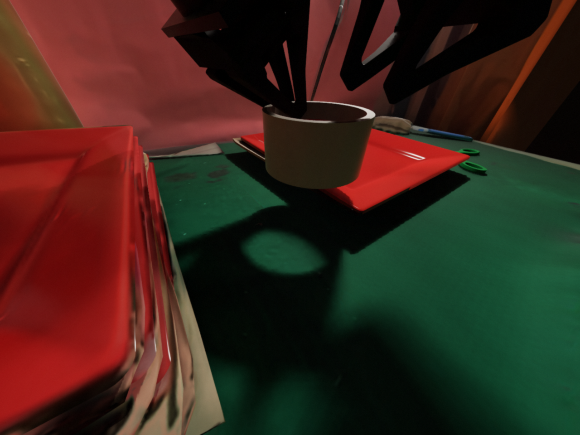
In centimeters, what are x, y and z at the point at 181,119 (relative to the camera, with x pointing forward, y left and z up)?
(35.9, 20.0, 18.1)

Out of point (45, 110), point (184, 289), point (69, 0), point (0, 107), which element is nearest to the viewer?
point (184, 289)

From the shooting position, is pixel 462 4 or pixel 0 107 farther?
pixel 0 107

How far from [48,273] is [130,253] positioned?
0.03 meters

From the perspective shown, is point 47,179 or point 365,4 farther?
point 47,179

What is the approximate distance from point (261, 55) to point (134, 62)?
1.037 feet

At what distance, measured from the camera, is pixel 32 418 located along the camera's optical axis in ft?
0.12

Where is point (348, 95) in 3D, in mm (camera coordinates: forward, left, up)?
(498, -150, 312)

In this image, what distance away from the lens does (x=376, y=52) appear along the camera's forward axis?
13.0 cm

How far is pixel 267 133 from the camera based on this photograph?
0.15m

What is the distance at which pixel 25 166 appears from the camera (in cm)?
15.8

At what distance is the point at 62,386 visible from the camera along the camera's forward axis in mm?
41

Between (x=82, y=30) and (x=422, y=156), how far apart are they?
51.2cm

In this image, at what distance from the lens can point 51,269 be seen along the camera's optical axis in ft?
0.23

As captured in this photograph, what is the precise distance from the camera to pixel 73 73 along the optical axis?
273 mm

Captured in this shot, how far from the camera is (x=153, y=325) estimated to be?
63 millimetres

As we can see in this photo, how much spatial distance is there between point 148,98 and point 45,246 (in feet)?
1.15
